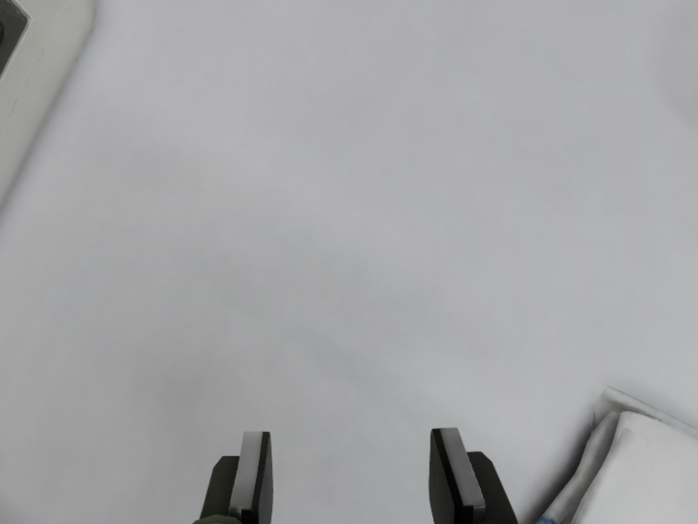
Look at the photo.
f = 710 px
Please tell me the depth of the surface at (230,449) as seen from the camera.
Around 332 millimetres.
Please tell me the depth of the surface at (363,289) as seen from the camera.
Around 345 millimetres.
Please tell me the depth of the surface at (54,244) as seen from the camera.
Around 352 millimetres.
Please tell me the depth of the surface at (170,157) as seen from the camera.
Around 360 millimetres.
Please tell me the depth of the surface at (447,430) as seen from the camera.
Around 174 millimetres.
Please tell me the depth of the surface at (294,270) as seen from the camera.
Around 348 millimetres.
